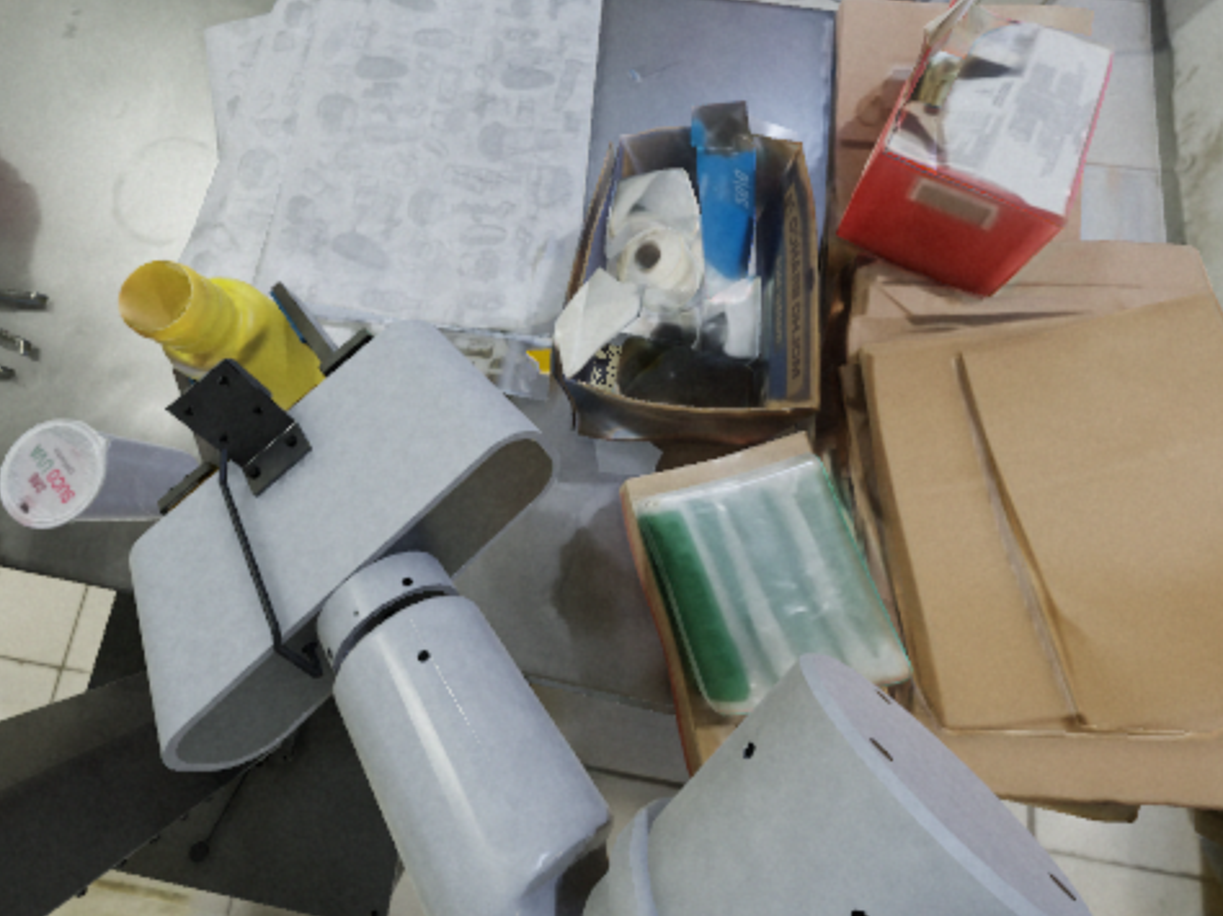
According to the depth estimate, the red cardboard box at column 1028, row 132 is 41 cm from the camera.
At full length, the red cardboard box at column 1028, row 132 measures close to 22 cm.
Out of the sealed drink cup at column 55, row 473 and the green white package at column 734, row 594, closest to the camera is the green white package.
